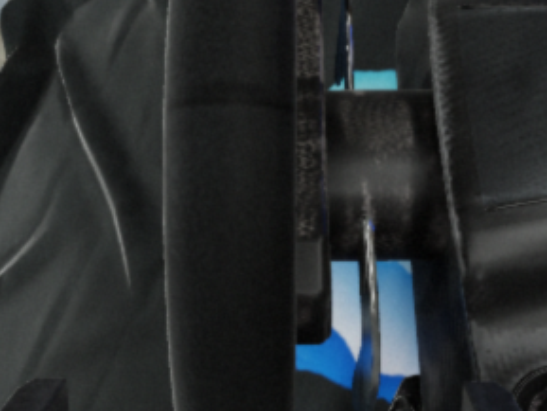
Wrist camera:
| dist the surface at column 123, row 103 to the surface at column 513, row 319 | 548 mm. |
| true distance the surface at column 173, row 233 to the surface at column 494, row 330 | 123 mm. |
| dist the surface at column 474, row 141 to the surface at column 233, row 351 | 118 mm. |
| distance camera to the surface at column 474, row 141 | 248 mm. |
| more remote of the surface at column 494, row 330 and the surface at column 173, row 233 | The surface at column 494, row 330. |
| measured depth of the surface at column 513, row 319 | 244 mm. |
